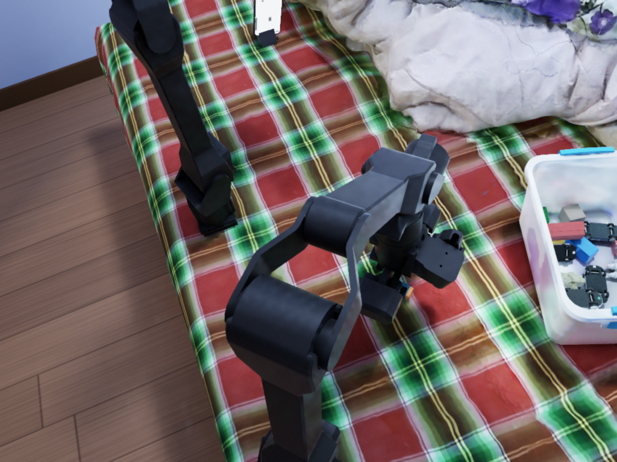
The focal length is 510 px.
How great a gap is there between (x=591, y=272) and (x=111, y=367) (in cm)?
109.3

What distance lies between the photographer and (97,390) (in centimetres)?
125.2

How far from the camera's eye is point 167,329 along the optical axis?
4.329ft

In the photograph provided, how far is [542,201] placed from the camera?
80.1cm

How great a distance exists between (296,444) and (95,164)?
1463 millimetres

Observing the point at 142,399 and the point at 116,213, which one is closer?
the point at 142,399

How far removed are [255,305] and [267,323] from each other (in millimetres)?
15

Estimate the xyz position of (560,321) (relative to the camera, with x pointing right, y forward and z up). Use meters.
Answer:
(0.325, 0.657, -0.117)

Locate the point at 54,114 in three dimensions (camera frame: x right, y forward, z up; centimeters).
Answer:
(-92.9, 186.4, 42.6)

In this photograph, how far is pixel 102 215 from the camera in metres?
1.566

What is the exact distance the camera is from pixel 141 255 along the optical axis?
1.462 m

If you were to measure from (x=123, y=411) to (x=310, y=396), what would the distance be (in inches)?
37.66

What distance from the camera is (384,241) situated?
0.620 meters

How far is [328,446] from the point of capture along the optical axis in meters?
0.524

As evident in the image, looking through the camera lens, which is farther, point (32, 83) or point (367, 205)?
point (32, 83)

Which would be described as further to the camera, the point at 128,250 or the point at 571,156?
the point at 128,250

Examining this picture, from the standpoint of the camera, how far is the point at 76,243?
4.971ft
